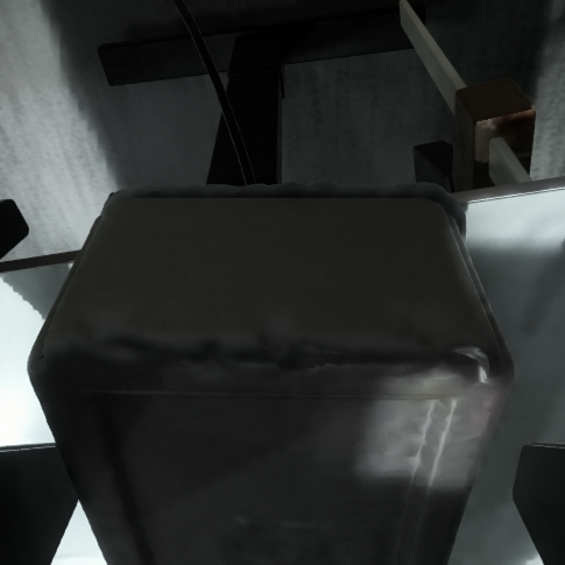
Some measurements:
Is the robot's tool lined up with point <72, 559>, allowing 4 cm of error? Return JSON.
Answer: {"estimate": false}
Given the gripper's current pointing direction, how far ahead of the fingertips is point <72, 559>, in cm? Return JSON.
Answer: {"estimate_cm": 2.9}
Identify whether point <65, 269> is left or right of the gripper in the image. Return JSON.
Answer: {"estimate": "left"}
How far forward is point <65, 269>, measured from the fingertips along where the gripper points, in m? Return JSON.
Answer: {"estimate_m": 0.007}
